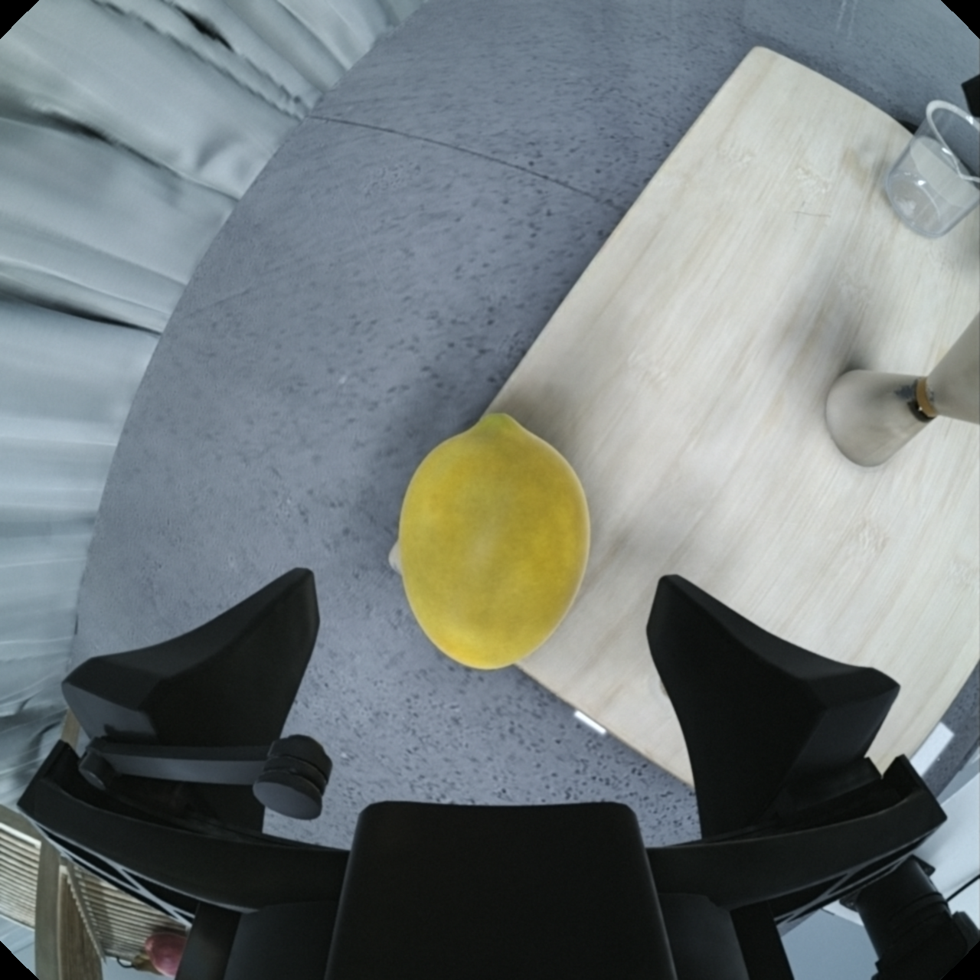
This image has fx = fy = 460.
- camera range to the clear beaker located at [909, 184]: 11cm
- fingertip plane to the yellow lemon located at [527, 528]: 1cm
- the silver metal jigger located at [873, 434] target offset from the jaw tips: right 14cm, up 5cm and forward 2cm
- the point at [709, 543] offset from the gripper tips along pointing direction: 4cm
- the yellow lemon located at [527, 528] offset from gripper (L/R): right 1cm
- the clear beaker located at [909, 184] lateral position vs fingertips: right 20cm
